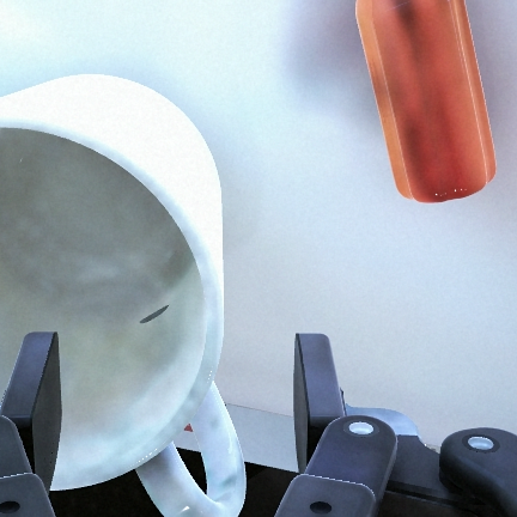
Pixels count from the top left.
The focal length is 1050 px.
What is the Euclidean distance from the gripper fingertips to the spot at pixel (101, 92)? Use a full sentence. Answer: Distance from the claw tips to the spot at pixel (101, 92) is estimated at 9.1 centimetres.
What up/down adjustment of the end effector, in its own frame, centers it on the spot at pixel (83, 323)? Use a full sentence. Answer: The gripper's vertical error to the spot at pixel (83, 323), expressed in its own frame, is 3.6 centimetres down.
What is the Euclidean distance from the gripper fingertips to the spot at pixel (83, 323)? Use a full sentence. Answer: Distance from the claw tips to the spot at pixel (83, 323) is estimated at 11.3 centimetres.
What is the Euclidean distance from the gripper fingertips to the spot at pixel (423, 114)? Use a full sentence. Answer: Distance from the claw tips to the spot at pixel (423, 114) is estimated at 11.6 centimetres.
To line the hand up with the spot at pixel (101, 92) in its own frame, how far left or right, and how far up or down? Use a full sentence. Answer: In gripper coordinates, pointing the fingers straight at the spot at pixel (101, 92) calls for a shift of 2.1 centimetres left and 4.3 centimetres up.
